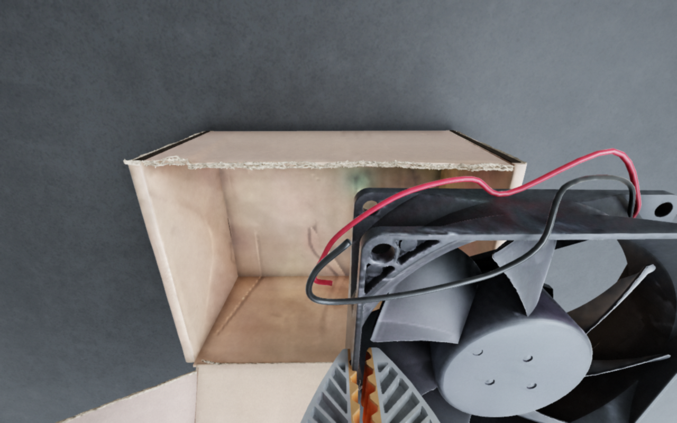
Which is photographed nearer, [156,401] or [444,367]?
[444,367]

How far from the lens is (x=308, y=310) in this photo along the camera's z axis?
0.705 ft

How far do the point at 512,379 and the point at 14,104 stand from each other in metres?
0.310

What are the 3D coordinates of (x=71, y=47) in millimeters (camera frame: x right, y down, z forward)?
(-166, -101, 182)

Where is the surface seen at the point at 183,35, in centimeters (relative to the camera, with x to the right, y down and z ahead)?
(-9.5, -10.8, 18.0)

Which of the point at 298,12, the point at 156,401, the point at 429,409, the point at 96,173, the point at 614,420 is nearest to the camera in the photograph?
the point at 429,409

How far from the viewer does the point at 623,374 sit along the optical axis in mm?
95

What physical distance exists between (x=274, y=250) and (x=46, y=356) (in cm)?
26.6

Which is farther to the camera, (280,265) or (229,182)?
(280,265)

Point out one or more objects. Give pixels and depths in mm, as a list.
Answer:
- black cooling fan [449,339]: 77 mm

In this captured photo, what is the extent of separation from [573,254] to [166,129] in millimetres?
335

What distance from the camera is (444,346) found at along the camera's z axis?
0.081m

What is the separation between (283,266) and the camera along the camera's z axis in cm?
24.7

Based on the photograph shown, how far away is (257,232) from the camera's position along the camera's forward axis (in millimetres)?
234

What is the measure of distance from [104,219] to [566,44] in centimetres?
34.8

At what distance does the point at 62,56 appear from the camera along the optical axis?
184mm

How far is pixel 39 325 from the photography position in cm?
27.5

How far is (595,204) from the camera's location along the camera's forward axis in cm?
7.6
